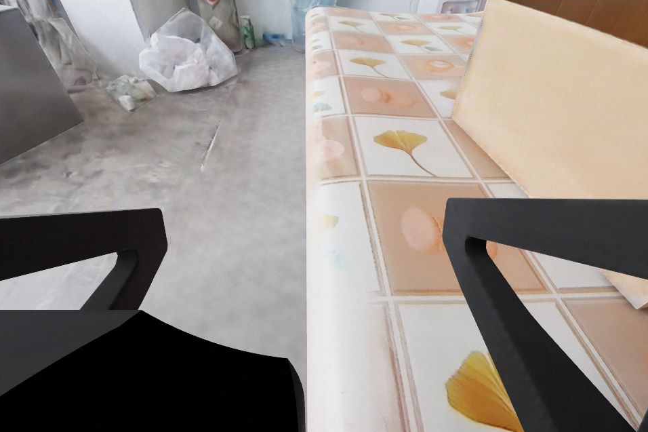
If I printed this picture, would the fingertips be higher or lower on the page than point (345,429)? higher
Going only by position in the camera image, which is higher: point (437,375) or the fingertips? the fingertips
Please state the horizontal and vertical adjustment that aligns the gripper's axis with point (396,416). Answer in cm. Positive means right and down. (3.8, 9.9)
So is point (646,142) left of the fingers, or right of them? right
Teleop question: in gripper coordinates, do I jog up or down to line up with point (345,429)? down
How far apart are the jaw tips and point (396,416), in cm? 10.7
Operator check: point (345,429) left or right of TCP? right
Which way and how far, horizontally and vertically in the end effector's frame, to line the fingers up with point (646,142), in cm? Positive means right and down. (18.0, -1.0)
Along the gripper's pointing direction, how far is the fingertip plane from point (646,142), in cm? 7.6
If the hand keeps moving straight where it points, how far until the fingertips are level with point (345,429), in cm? 0.6
